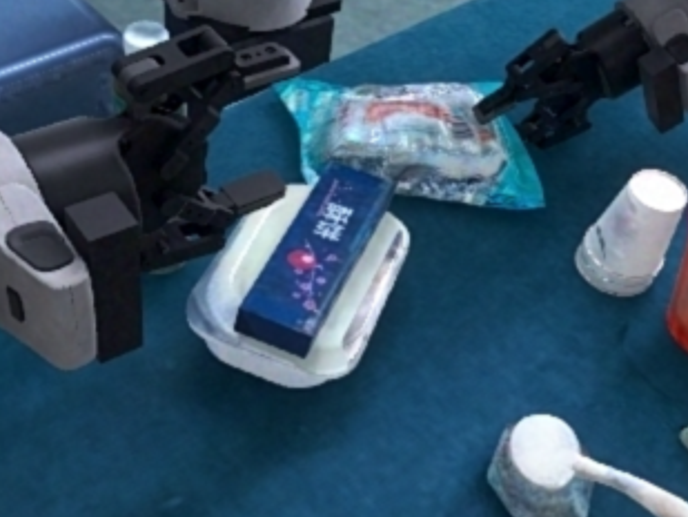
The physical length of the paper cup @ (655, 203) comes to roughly 9.8 cm.
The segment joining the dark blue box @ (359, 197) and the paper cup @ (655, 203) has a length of 25.5 cm.
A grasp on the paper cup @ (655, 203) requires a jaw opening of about 6.2 cm.
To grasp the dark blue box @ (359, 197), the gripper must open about 6.2 cm.
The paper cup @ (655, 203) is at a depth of 83.8 cm.
